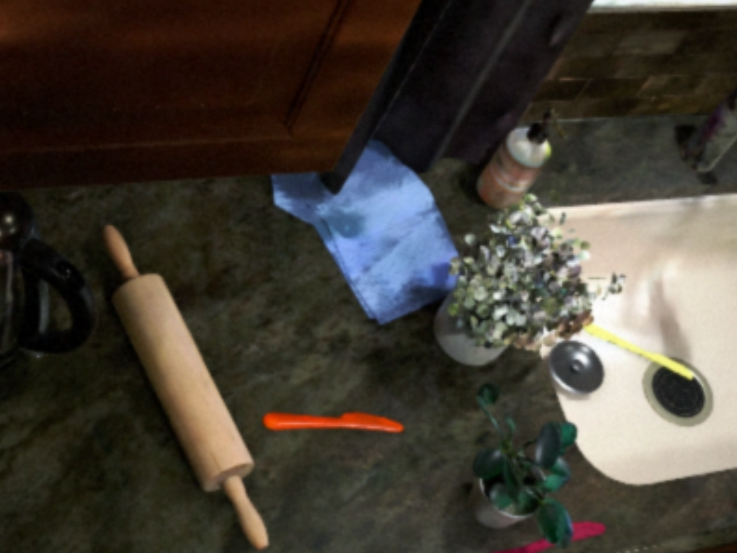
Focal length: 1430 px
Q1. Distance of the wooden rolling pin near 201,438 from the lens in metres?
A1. 1.55

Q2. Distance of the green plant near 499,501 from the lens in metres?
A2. 1.60

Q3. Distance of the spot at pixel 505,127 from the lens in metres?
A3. 1.89

